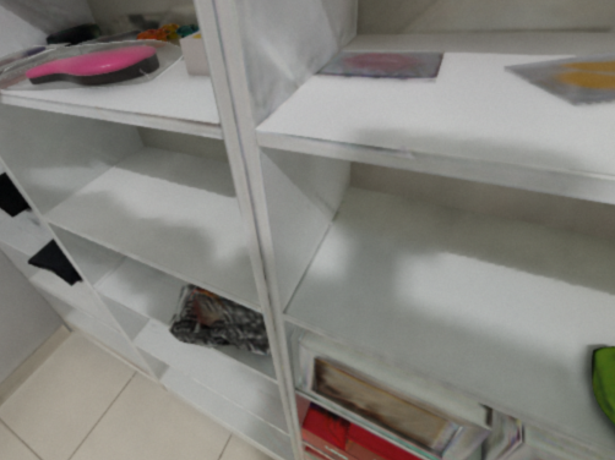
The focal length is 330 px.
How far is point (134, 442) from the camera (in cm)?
103.4
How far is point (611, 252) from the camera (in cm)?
42.0
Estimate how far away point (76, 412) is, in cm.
112.3
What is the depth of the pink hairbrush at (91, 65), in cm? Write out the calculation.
Actual size ≈ 21.4 cm
Edge pixels: (1, 73), (179, 59)
Size in pixels = sqrt((179 - 1)^2 + (73 - 59)^2) = 179 px
Depth = focal length * actual size / size in pixels = 330 * 21.4 / 179 = 39.5 cm
